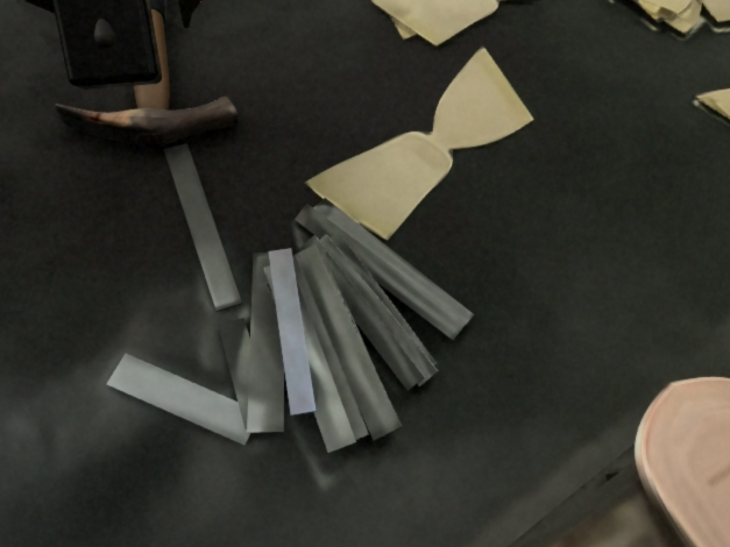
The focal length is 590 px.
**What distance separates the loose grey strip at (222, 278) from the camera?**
16.2 in

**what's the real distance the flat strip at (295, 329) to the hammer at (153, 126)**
7.4 in

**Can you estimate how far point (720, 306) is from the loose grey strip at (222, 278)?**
14.6 in

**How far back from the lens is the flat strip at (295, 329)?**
14.9 in

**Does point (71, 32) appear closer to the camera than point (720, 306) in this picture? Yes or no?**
yes

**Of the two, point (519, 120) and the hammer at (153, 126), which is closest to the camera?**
the hammer at (153, 126)

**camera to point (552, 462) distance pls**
15.3 in

